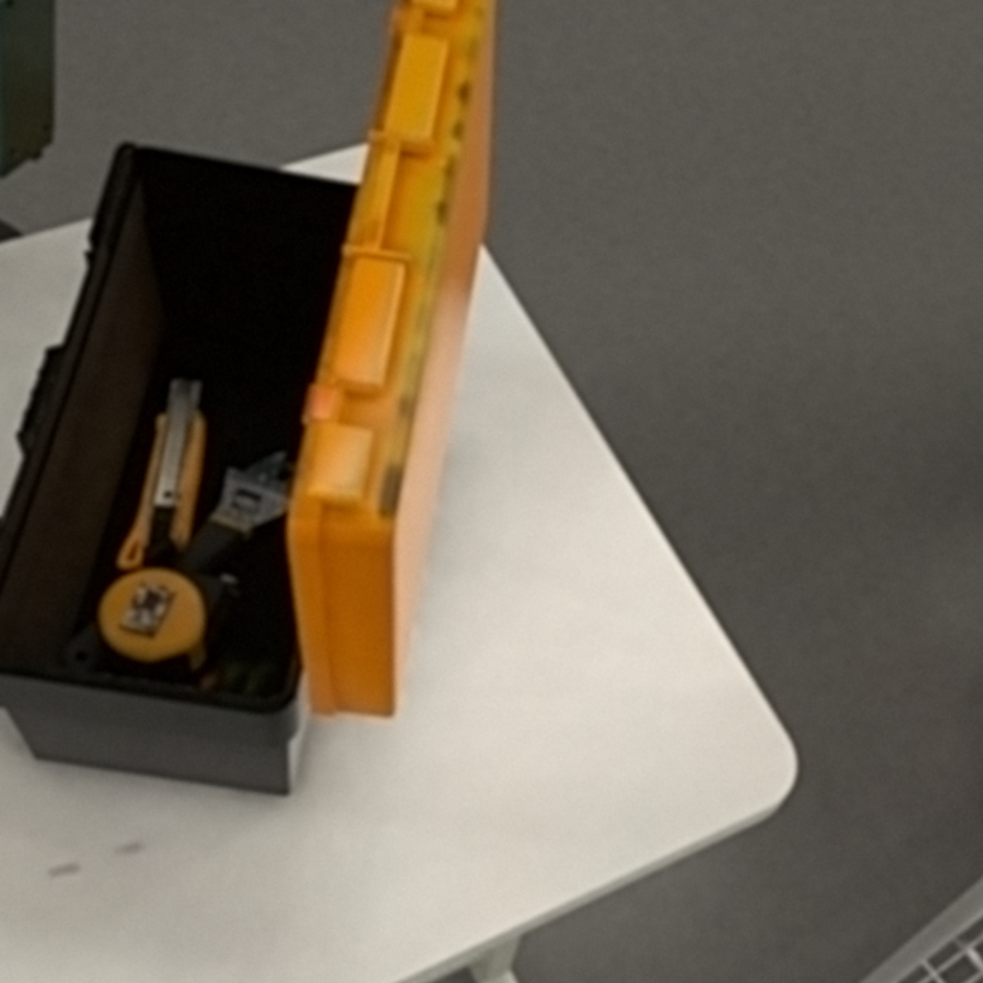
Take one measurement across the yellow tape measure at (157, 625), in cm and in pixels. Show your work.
True size: about 6.8 cm
Endpoints: (96, 617), (216, 633)
Apparent size = sqrt((216 - 96)^2 + (633 - 617)^2) = 121 px
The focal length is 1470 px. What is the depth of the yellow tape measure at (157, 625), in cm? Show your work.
Depth = focal length * true size / apparent size = 1470 * 6.8 / 121 = 82.6 cm
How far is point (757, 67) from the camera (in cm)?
229.9
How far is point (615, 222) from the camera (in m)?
2.12
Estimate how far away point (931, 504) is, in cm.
197.0
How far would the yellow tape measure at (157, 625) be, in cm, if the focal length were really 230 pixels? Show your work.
Depth = focal length * true size / apparent size = 230 * 6.8 / 121 = 12.9 cm
